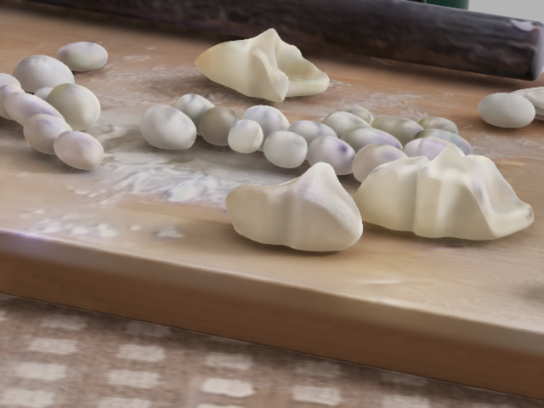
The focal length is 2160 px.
What's the depth to the dumpling located at (275, 59) in centimeters?
=> 80.2
how far away is the spot at (91, 201) from the camera in this shot
Give it in centimeters.
=> 67.7
How far back from the lens is the spot at (529, 105) in centimeters?
=> 78.9
If you measured straight from the spot at (353, 82) to the dumpling located at (275, 59) with a ruler, what would you get in centimeters?
=> 5.0
what is distance of the spot at (97, 59) to the camera
Give it in centimeters.
=> 82.3
please estimate depth for the spot at (246, 316)
Give it in centimeters.
=> 62.4
